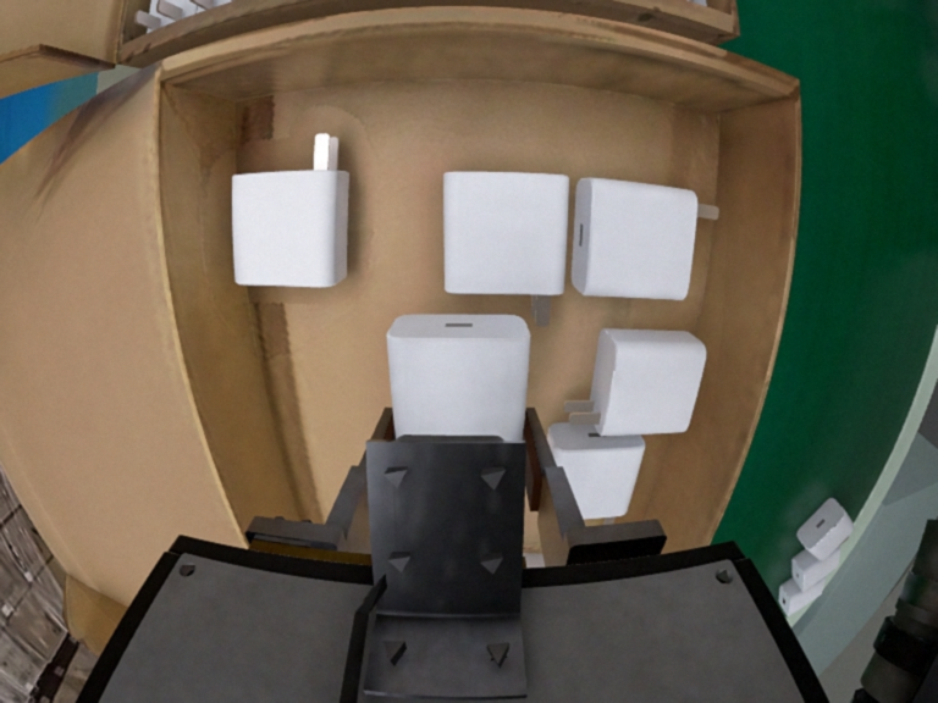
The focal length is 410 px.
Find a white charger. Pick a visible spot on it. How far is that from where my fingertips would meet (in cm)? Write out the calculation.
Where the fingertips would meet: at (459, 425), depth: about 17.4 cm
White charger: at (519, 226), depth: about 15.6 cm
Forward = object depth - fingertip depth = 15.6 - 17.4 = -1.8 cm
Right of the fingertips: about 2.4 cm
Down from the fingertips: about -8.1 cm
Distance = sqrt(forward^2 + right^2 + down^2) = sqrt((-1.8)^2 + 2.4^2 + (-8.1)^2) = 8.6 cm
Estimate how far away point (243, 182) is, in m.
0.147
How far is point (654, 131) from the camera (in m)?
0.164
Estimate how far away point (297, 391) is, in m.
0.215
